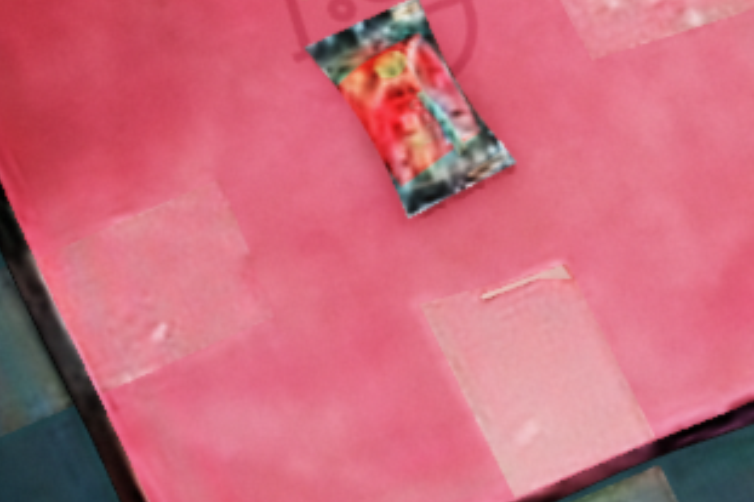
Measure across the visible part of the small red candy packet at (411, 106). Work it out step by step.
Actual size: about 7.1 cm
Endpoints: (361, 21), (461, 191)
Size in pixels = sqrt((461 - 361)^2 + (191 - 21)^2) = 197 px
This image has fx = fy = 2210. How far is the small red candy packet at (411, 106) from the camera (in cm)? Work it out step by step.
Distance = focal length * actual size / size in pixels = 2210 * 7.1 / 197 = 79.6 cm
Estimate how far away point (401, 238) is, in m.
0.761
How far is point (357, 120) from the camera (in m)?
0.767
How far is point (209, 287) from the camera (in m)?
0.753
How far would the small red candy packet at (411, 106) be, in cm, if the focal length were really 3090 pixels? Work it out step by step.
Distance = focal length * actual size / size in pixels = 3090 * 7.1 / 197 = 111.4 cm
